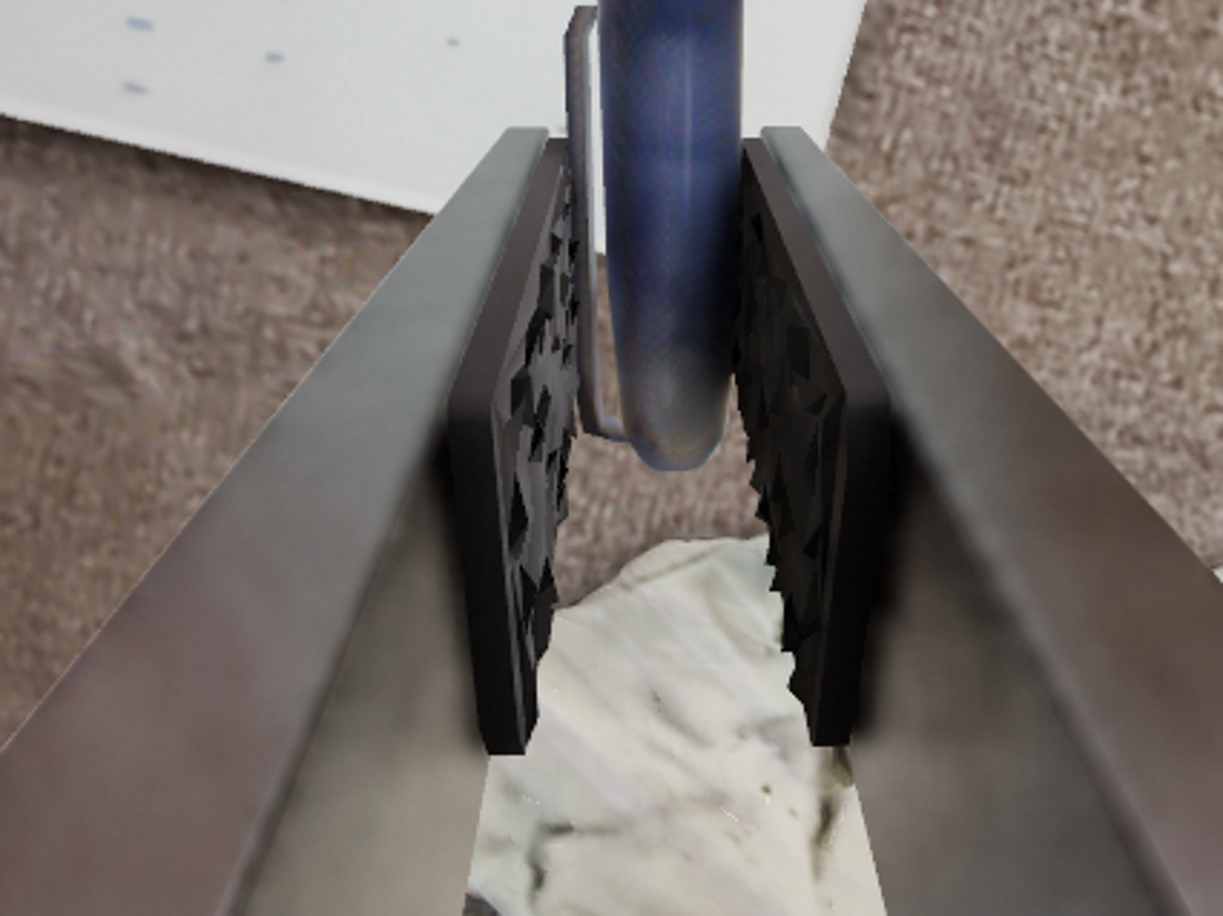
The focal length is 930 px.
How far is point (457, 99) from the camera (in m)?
0.156
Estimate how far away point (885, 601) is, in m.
0.043
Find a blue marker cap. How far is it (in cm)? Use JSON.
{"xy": [696, 58], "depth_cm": 7.4}
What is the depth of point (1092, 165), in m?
0.182
